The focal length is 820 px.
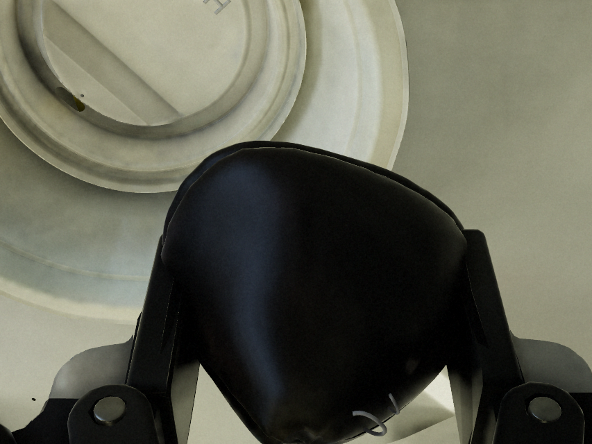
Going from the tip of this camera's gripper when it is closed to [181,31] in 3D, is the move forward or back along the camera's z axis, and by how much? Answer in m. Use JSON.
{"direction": "forward", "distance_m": 0.083}

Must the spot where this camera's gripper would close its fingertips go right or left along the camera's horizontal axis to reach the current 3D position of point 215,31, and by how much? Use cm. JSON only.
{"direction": "left", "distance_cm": 2.9}

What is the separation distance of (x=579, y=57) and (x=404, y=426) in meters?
0.182

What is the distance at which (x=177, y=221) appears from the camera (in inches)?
5.47

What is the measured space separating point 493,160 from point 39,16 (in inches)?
5.89

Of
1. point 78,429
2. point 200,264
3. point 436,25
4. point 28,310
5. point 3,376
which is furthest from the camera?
point 3,376

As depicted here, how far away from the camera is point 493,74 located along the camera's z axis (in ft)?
0.834

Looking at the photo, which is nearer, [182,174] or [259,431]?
[259,431]

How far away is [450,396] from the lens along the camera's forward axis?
13.60 inches

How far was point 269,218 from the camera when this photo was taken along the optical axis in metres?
0.128

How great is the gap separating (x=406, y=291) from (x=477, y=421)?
0.077 feet

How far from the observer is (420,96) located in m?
0.260

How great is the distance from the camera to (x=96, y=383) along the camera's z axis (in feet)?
0.416

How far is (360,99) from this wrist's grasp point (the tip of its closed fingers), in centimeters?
6.5

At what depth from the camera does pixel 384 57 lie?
0.193m

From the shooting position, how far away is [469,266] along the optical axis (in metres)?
0.141

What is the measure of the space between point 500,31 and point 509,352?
0.479 feet

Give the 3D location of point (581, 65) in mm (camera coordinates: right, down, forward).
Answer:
(88, -48, 251)

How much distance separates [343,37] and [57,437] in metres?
0.129

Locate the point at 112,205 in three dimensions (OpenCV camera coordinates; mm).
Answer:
(-59, -5, 264)

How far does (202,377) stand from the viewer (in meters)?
0.345

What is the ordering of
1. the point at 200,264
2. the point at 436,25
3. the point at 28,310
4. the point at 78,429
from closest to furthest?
1. the point at 78,429
2. the point at 200,264
3. the point at 436,25
4. the point at 28,310

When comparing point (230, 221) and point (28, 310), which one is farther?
point (28, 310)

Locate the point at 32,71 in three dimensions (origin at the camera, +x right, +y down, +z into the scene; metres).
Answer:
(-0.079, -0.045, 0.249)

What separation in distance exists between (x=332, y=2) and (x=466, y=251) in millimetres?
91

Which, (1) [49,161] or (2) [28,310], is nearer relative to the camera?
(1) [49,161]

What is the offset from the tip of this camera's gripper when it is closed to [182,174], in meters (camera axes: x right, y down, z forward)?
(-0.041, -0.023, 0.097)
